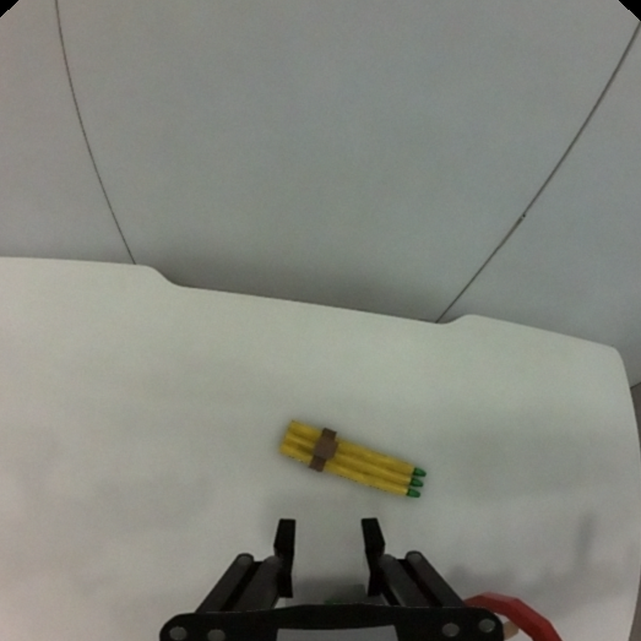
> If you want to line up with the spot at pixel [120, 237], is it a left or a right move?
Left.
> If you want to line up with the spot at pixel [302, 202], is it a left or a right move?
Left.
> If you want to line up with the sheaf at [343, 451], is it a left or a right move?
Right.
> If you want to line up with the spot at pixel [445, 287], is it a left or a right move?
Right.
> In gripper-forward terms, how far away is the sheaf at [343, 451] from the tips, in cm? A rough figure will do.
15 centimetres.
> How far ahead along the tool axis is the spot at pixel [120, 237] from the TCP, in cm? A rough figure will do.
19 centimetres.
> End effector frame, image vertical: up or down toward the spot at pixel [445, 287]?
Up.
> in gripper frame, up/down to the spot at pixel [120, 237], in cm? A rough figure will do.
Up: 19 centimetres.
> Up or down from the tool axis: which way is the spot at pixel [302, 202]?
Up.
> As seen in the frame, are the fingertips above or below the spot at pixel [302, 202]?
Below.
